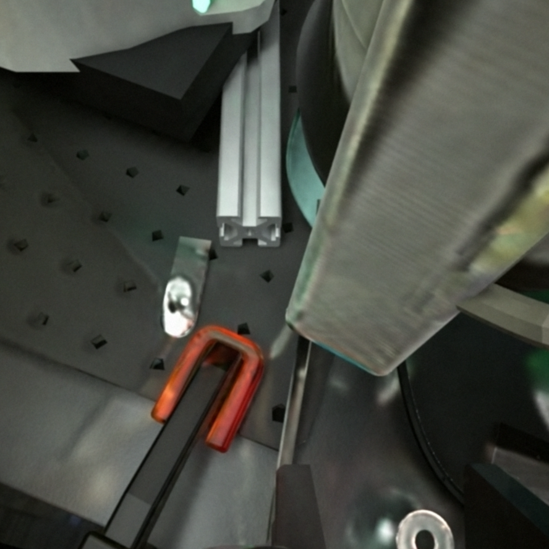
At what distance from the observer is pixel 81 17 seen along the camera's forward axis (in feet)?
0.59

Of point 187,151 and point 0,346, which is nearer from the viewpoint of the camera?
point 0,346

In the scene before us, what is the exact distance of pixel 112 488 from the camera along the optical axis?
0.19 metres

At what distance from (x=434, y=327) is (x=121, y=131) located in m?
0.19

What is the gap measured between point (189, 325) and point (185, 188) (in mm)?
68

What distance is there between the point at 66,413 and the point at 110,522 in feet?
0.21

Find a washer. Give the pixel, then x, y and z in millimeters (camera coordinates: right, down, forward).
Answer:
(422,520), at (54, 90, 182)

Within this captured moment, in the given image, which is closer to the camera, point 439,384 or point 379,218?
point 379,218

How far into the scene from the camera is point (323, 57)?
3.46 inches

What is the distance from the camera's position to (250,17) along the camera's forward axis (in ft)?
0.67

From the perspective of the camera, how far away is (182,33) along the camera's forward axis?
0.20 metres

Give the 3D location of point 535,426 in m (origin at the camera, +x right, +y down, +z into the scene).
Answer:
(0.105, 0.061, 0.201)

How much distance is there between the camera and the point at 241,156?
204 millimetres

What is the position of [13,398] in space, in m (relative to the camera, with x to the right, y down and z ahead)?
(-0.102, 0.049, 0.198)

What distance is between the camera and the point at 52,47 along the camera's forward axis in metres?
0.19

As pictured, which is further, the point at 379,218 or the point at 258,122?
the point at 258,122

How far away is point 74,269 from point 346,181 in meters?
0.17

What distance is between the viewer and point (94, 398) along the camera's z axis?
0.20m
